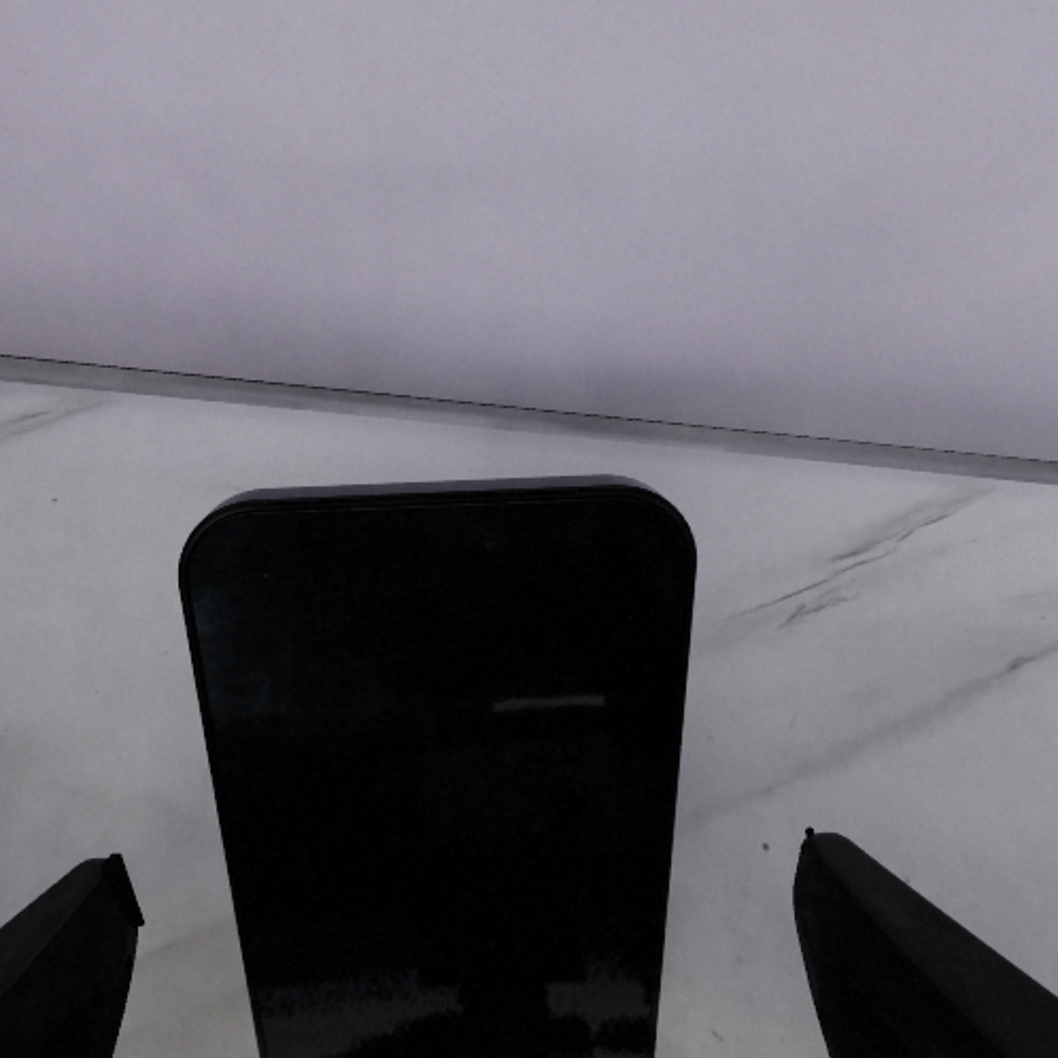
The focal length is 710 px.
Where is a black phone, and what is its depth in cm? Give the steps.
Pixel: (389, 721)
Opposite edges: (225, 854), (673, 836)
Size in the image = sqrt((673 - 225)**2 + (854 - 836)**2) = 448 px
True size ~ 7.0 cm
Depth = focal length * true size / size in the image = 710 * 7.0 / 448 = 11.1 cm
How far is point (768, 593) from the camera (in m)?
0.267
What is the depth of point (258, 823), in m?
0.109
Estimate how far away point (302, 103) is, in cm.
22.1
